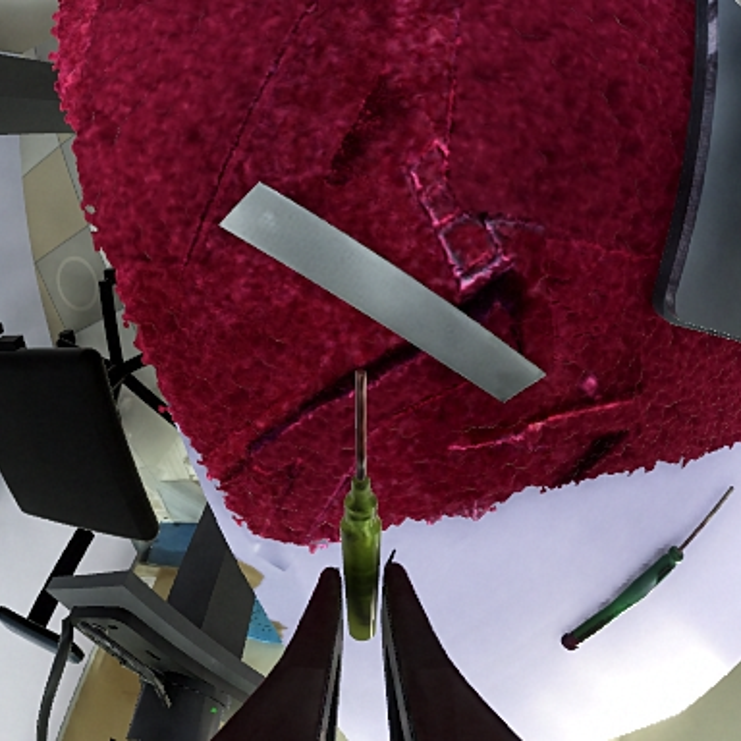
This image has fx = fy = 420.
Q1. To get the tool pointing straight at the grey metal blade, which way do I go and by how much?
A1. right by 0 cm / up by 6 cm

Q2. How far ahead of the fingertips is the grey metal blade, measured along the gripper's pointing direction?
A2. around 5 cm

